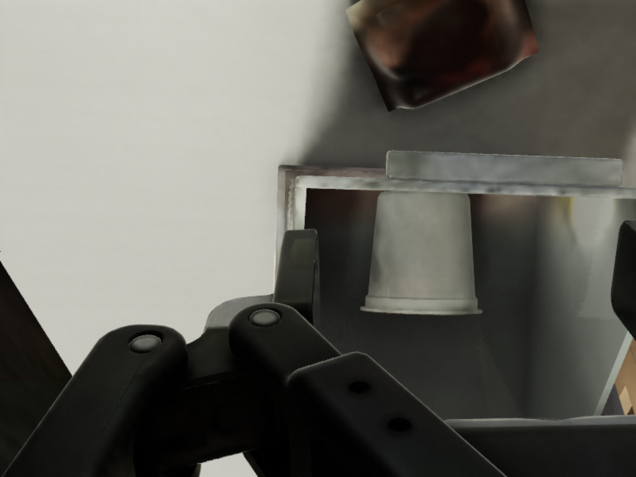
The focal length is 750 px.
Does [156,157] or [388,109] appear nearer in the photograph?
[388,109]

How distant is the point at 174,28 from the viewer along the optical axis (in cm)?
25.6

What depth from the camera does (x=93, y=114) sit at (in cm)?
28.4

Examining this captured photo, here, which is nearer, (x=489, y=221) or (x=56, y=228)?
(x=489, y=221)

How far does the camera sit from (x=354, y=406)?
0.300ft

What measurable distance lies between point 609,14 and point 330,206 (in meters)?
0.123

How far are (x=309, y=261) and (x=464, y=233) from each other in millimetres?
142

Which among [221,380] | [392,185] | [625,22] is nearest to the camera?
[221,380]

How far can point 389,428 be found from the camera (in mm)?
87

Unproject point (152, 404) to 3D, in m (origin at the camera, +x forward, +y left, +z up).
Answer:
(0.108, 0.024, -0.024)

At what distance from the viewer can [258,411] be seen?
0.120 meters

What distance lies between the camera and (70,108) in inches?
11.09

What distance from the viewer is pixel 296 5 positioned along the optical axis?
0.822ft

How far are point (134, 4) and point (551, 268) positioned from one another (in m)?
0.181

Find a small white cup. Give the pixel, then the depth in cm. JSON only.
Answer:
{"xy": [431, 265], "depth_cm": 26.9}

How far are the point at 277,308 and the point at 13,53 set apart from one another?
0.188m

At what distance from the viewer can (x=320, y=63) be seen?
10.57 inches

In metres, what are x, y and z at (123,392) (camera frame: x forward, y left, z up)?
(0.104, 0.027, -0.021)
